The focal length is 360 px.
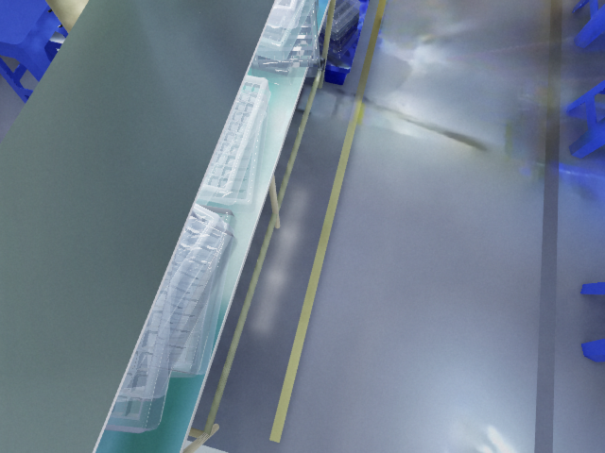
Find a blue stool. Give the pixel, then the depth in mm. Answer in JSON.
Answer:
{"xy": [595, 136], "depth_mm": 1751}

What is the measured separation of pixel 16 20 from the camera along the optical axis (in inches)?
59.89

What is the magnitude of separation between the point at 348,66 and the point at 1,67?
1.64 m

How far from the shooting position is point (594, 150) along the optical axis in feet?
5.93

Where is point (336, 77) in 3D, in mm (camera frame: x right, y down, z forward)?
(184, -816, 1961)

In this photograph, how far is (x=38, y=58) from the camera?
157.8 cm

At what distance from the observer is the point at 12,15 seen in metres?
1.53

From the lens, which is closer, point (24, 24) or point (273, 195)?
point (273, 195)

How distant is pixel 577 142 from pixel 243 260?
191.5 centimetres

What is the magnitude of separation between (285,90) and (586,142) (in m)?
1.65

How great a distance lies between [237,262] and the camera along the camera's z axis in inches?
34.53

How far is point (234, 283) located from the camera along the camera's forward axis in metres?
0.86

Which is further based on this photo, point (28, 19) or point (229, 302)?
point (28, 19)

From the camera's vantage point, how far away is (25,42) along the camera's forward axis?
150.2 centimetres

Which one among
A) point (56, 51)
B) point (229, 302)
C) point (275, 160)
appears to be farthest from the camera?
point (56, 51)

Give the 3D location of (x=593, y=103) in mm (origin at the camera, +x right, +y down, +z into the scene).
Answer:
(1459, -619, 1796)

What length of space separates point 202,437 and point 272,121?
104.4 centimetres

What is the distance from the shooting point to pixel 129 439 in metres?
0.74
